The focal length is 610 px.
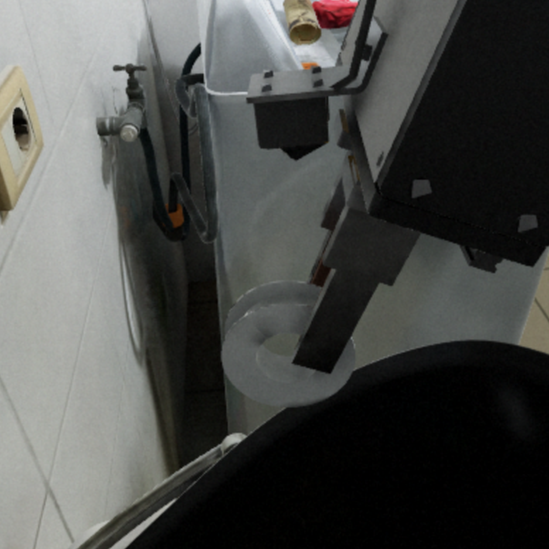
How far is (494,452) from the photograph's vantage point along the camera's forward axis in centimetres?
35.7

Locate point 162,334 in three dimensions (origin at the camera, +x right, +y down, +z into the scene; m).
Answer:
(-0.245, 0.130, 1.341)

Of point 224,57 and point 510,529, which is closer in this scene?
point 510,529

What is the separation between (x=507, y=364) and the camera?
0.983 ft

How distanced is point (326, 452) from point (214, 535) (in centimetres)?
8.0

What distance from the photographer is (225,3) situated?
31.76 inches

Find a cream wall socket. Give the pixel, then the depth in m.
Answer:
[7,146], 0.492 m

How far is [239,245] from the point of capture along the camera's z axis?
1.025 meters

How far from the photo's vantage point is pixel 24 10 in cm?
59.5

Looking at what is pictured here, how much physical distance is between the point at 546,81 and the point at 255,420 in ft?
4.076

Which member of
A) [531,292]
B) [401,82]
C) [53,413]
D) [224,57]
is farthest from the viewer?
[531,292]

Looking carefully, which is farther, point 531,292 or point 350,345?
point 531,292

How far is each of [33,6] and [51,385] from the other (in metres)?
0.388

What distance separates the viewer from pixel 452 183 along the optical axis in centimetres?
13.6

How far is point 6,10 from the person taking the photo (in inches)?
21.44

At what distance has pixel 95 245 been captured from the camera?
2.643ft

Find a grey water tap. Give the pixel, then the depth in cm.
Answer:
(136, 111), 88.5 cm

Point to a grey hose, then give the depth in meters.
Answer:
[207,150], 0.854 meters

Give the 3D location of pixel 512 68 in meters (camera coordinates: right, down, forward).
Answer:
(0.048, -0.041, 0.122)

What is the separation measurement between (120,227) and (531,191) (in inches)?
35.56
